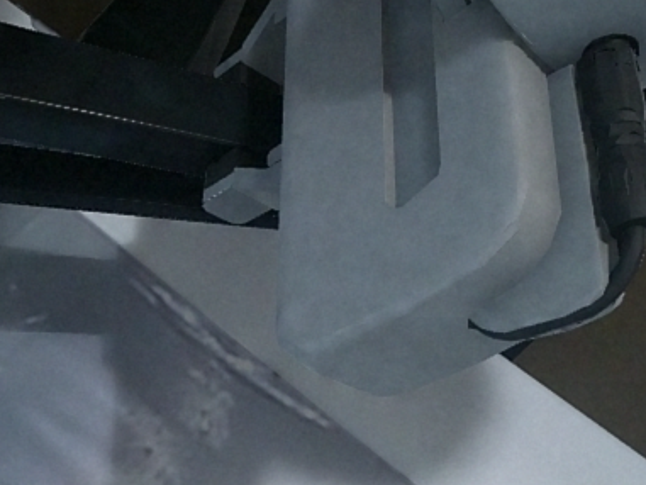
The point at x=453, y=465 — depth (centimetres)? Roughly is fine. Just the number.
41
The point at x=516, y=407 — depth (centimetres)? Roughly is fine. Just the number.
43
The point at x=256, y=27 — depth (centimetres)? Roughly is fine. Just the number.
33
